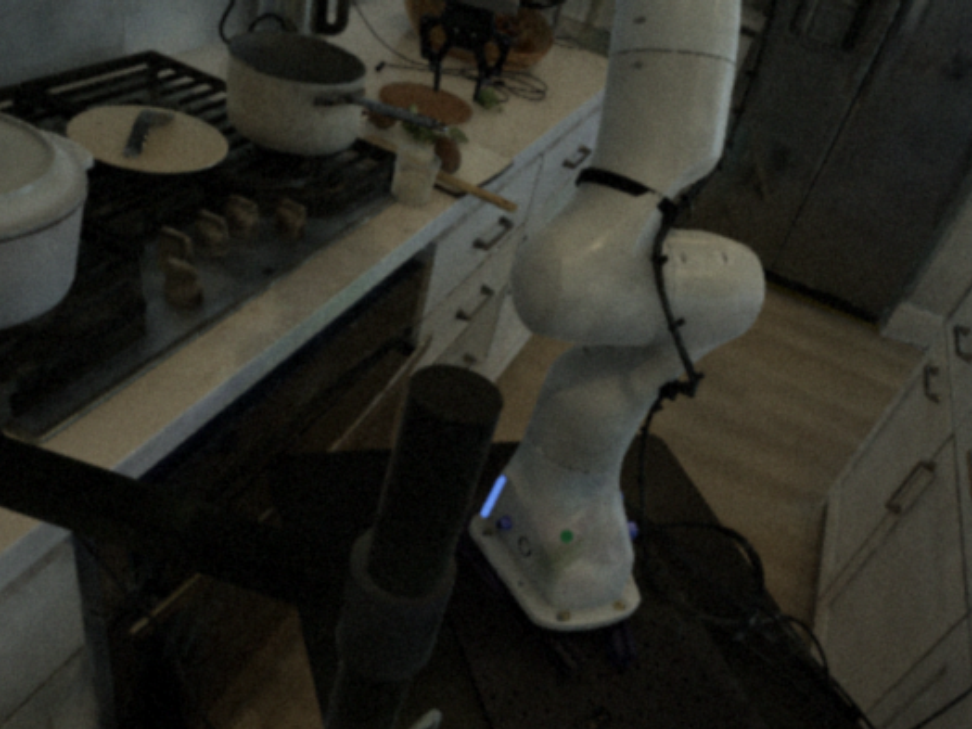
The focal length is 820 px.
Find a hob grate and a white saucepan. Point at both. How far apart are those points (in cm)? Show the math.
Hob grate: at (180, 69), depth ≈ 135.6 cm
White saucepan: at (273, 99), depth ≈ 113.4 cm
Difference across the image ≈ 25.7 cm
Depth difference = 135.6 - 113.4 = 22.2 cm
Straight-line distance = √(difference across the image² + depth difference²) = √(25.7² + 22.2²) = 34.0 cm
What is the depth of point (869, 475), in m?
2.11
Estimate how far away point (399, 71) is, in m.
1.72
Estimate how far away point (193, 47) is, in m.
1.53
